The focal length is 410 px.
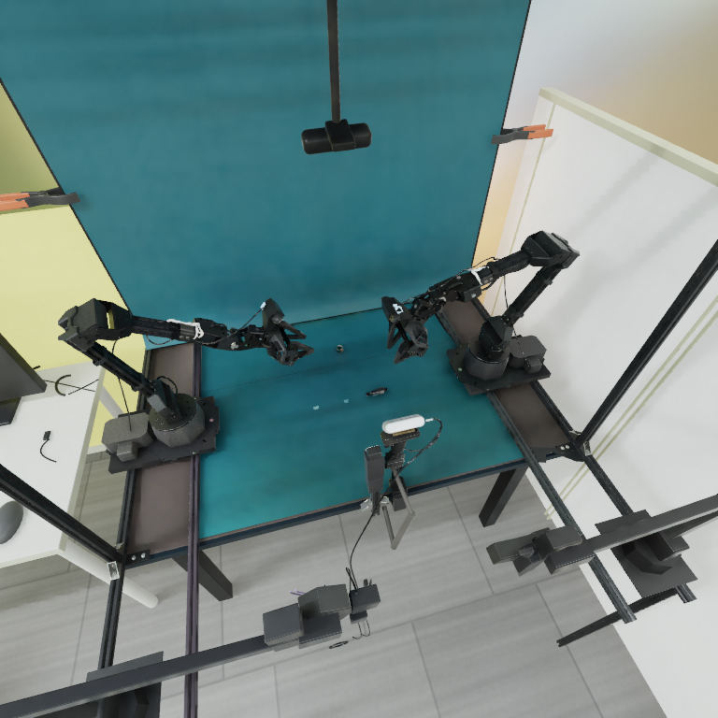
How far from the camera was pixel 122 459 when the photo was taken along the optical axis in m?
1.07

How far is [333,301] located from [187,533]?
86.3cm

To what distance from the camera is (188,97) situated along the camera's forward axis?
3.112 ft

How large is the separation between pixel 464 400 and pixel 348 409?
1.168ft

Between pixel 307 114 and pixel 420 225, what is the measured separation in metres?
0.50

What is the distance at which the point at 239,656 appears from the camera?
2.083ft

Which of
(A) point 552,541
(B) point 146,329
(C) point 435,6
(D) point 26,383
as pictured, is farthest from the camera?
(D) point 26,383

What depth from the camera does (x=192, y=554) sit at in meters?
0.94

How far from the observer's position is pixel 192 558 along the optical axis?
93.4 centimetres

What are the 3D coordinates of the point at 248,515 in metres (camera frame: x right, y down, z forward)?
(-0.276, 0.390, 1.011)

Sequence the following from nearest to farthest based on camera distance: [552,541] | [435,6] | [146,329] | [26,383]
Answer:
[552,541] < [146,329] < [435,6] < [26,383]

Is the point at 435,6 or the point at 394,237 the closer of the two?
the point at 435,6

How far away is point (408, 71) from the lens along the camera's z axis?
1023mm

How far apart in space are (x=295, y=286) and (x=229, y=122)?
1.743 ft

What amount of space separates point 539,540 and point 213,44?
1.21m

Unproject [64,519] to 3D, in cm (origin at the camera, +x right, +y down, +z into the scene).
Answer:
(-54.5, 29.7, 75.2)

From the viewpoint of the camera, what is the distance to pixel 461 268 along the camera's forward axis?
1.53 meters

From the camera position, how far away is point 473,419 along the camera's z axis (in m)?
1.20

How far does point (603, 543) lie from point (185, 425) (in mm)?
965

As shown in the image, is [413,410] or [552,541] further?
[413,410]

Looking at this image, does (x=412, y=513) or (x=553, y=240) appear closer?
(x=412, y=513)

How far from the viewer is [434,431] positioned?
1.17 metres

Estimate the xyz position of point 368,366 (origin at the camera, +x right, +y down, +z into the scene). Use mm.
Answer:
(32, 26, 1342)
